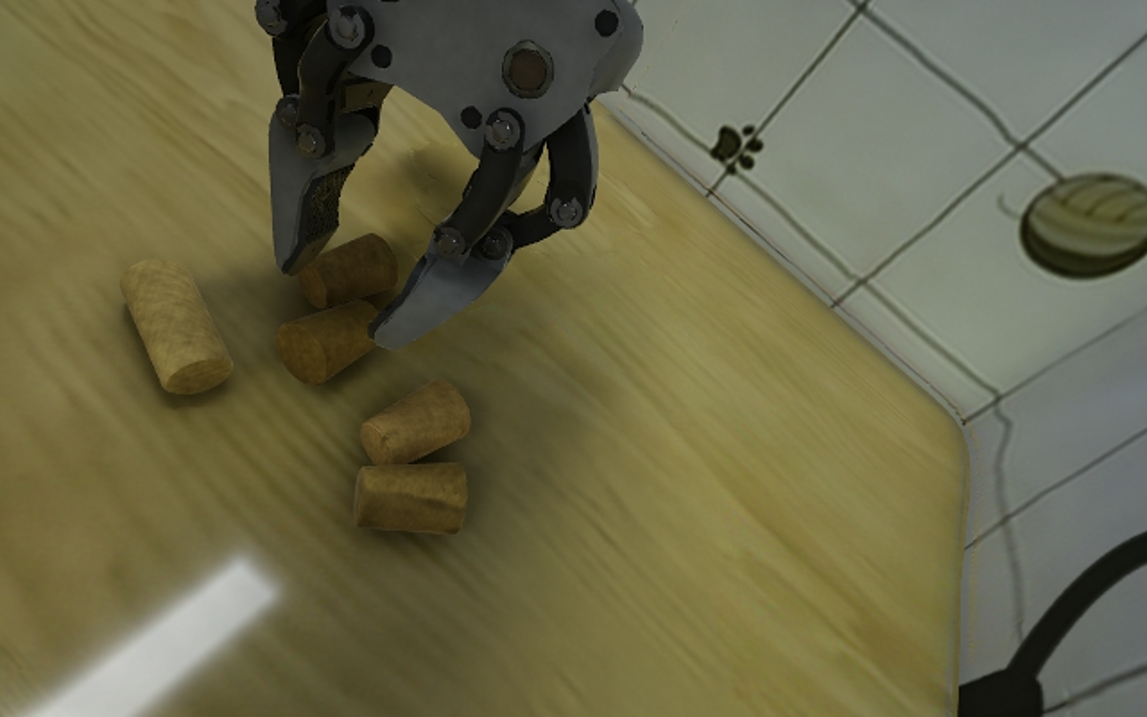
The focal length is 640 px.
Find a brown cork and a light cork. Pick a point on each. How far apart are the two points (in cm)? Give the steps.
Brown cork: pixel (321, 334), depth ≈ 20.3 cm
Light cork: pixel (180, 337), depth ≈ 18.2 cm
Difference in the image plane ≈ 3.2 cm
Depth difference = 20.3 - 18.2 = 2.1 cm
Straight-line distance = sqrt(difference in the image plane^2 + depth difference^2) = sqrt(3.2^2 + 2.1^2) = 3.8 cm
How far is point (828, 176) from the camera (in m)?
0.416
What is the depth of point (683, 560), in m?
0.249
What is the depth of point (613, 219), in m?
0.377
